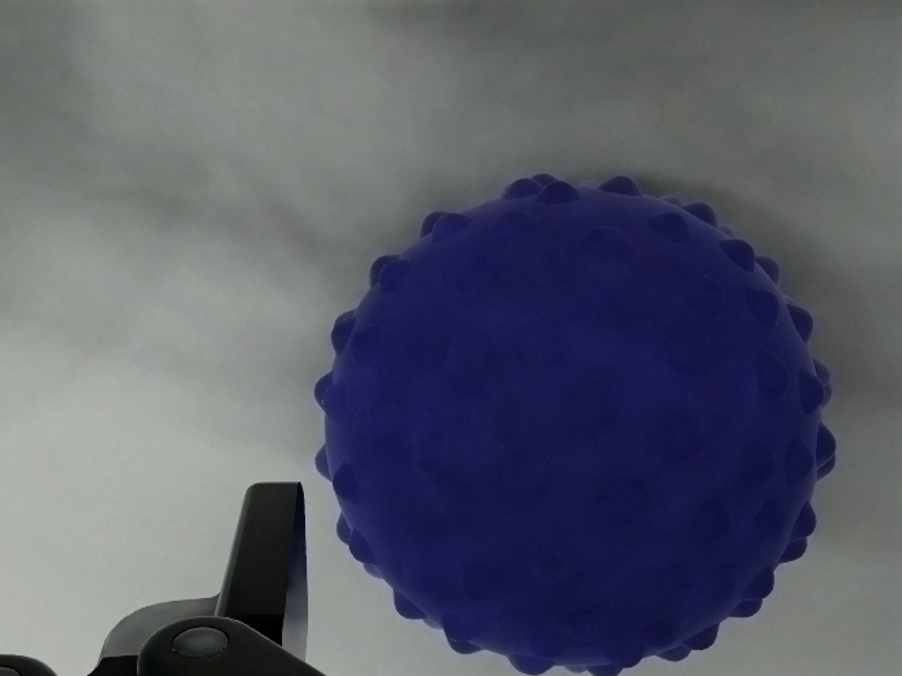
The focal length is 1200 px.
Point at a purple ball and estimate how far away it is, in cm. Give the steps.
Pixel: (572, 334)
Endpoints: (334, 349), (811, 498)
Size in the image = sqrt((811 - 334)**2 + (498 - 349)**2) = 500 px
Actual size ~ 7.7 cm
Distance from the camera = focal length * actual size / size in the image = 1200 * 7.7 / 500 = 18.5 cm
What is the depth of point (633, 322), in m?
0.17
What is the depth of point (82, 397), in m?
0.25
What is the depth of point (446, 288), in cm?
18.0
